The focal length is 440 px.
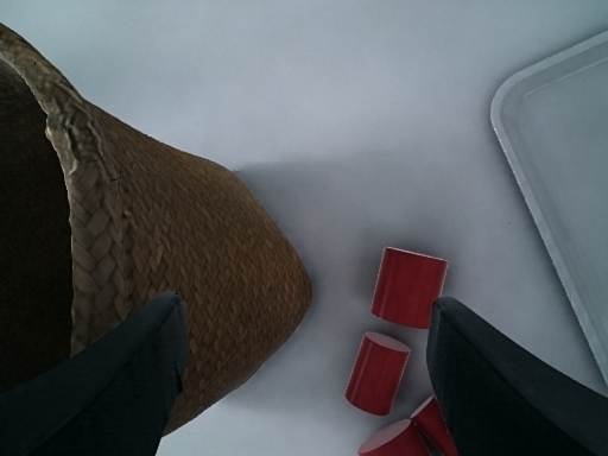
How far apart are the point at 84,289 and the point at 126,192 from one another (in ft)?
0.162

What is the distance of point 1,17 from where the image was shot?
55.9 centimetres

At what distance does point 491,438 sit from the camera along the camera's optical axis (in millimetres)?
82

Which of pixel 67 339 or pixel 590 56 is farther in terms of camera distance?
pixel 67 339

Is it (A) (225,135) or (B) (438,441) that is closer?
(B) (438,441)

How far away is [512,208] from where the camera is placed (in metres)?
0.320

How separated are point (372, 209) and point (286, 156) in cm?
9.2

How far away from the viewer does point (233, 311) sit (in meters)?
0.253

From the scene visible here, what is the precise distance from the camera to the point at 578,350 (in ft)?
0.981

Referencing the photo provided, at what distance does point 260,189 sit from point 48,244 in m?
0.184

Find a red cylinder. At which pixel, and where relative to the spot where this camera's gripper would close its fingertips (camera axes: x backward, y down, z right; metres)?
(413, 283), offset (-0.181, 0.011, 0.073)

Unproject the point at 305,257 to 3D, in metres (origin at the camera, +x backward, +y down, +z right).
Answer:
(-0.380, 0.025, 0.002)

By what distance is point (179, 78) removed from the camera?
44.4 cm

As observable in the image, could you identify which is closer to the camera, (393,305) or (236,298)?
(236,298)

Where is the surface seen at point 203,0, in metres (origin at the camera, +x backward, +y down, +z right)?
(-0.439, -0.225, -0.099)

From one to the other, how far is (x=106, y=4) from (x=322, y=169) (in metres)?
0.326

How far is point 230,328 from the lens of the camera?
25.4 cm

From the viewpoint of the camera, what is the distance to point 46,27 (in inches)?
20.68
